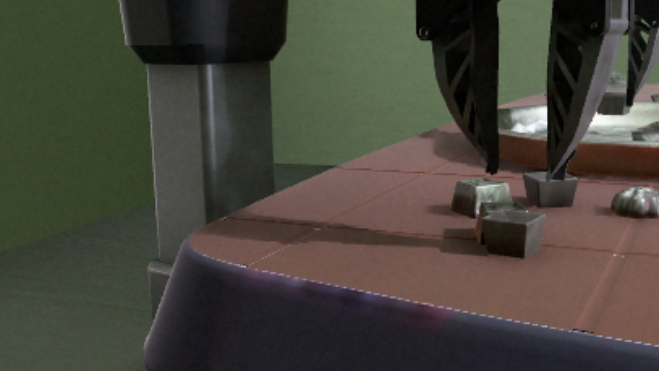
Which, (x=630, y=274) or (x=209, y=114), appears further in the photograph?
(x=209, y=114)

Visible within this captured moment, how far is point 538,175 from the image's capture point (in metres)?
0.46

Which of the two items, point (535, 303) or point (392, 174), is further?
point (392, 174)

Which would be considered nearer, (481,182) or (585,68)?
(585,68)

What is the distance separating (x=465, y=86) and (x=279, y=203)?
0.15m

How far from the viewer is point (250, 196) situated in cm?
88.1

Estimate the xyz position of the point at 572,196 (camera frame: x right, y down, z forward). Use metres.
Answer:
(0.132, 0.006, 0.439)

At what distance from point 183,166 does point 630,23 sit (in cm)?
59.8

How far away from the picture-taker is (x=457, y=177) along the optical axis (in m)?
0.54

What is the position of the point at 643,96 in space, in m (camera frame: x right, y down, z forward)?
(0.426, -0.121, 1.096)

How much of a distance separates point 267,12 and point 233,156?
153 millimetres

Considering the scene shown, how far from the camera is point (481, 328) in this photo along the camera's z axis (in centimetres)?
27.6

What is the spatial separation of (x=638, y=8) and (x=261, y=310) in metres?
0.41

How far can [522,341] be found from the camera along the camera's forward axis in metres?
0.27

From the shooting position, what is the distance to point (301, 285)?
32.4 cm

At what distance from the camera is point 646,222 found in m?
0.40

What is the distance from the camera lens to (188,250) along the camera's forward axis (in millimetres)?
379
